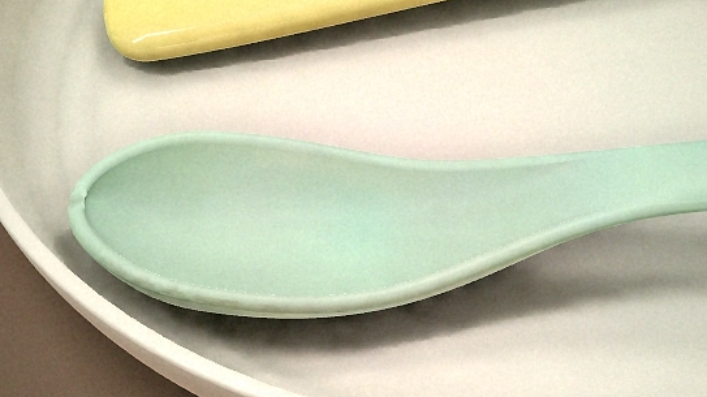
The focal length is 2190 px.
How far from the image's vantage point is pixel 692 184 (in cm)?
31.5

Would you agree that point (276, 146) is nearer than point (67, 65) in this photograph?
Yes

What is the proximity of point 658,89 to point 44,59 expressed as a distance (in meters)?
0.102

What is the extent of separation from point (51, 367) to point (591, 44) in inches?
4.19

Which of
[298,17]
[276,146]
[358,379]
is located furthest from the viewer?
[298,17]

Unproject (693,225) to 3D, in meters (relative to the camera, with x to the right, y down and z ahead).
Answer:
(0.052, 0.004, 0.337)

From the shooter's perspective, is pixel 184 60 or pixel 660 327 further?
pixel 184 60

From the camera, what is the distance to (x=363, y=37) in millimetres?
376

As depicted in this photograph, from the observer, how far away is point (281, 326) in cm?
32.9

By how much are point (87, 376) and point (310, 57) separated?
72 millimetres

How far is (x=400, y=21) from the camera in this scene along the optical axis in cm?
37.8

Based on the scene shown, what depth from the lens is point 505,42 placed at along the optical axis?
372 mm

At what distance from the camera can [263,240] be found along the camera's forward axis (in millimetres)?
337

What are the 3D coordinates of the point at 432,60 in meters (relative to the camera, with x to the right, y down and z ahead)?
(0.013, -0.023, 0.370)

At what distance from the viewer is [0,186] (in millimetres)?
321

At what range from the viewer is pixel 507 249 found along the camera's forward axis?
318mm

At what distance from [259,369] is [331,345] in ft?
0.040
